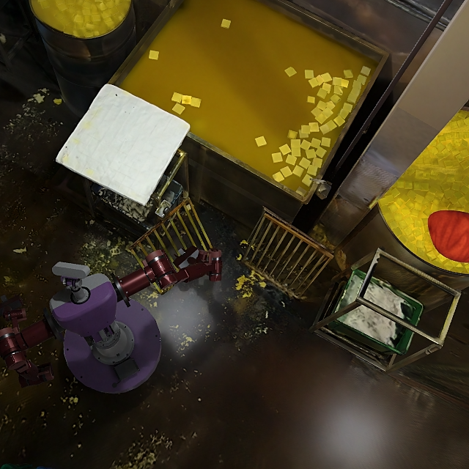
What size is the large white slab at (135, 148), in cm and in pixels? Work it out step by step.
True size ≈ 52.0 cm
Endpoints: (80, 120), (167, 165)
Size in pixels = √((167 − 80)² + (165 − 120)²) = 98 px
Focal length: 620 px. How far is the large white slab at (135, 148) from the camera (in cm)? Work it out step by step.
Depth = focal length × true size / size in pixels = 620 × 52.0 / 98 = 329.0 cm
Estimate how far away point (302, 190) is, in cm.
340.9
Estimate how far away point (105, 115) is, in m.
3.255
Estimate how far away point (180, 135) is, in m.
3.261
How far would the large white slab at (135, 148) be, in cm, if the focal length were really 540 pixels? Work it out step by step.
Depth = focal length × true size / size in pixels = 540 × 52.0 / 98 = 286.5 cm
